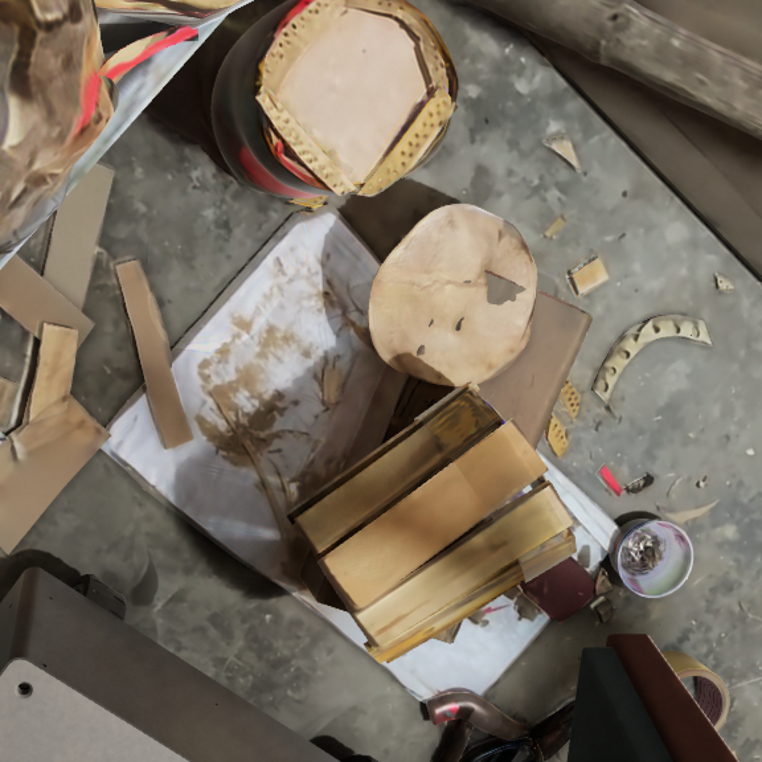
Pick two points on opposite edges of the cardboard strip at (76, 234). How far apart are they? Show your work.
True size ≈ 4.7 cm
Opposite edges: (52, 229), (99, 239)
Size in pixels = sqrt((99 - 52)^2 + (239 - 229)^2) = 48 px
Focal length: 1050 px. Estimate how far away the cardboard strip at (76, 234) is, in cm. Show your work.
Depth = focal length * true size / size in pixels = 1050 * 4.7 / 48 = 102.8 cm
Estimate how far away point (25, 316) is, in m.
1.078
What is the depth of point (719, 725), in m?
1.230
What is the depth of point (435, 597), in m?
0.929
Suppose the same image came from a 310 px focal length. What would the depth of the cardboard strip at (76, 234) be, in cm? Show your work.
Depth = focal length * true size / size in pixels = 310 * 4.7 / 48 = 30.4 cm
